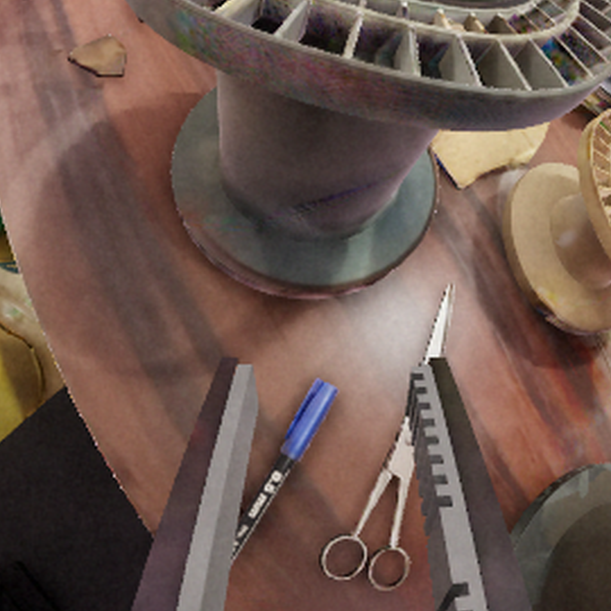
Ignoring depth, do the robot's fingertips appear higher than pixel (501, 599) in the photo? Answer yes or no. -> yes
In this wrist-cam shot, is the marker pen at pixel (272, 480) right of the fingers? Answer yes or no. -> no
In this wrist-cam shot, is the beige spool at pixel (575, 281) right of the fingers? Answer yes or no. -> yes
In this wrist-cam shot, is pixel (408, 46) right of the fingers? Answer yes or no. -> yes
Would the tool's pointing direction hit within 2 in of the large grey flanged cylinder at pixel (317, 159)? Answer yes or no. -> yes
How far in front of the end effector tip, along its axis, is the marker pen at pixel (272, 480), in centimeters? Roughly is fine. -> 6
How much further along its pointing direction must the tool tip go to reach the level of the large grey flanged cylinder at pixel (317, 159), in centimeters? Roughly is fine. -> 9
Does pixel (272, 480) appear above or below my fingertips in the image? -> below
